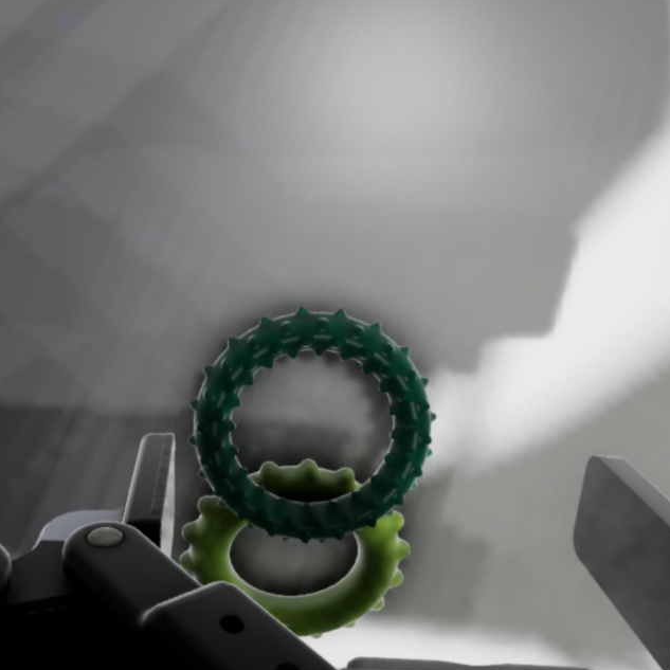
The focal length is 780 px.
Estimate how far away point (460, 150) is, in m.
0.181
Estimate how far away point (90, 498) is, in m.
0.227
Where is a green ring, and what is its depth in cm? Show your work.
Position in the image: (339, 336)
Opposite edges: (193, 419), (430, 432)
Size in pixels = sqrt((430 - 193)**2 + (432 - 419)**2) = 237 px
Real size ~ 6.0 cm
Distance from the camera = focal length * real size / size in pixels = 780 * 6.0 / 237 = 19.7 cm
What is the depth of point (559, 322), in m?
0.200
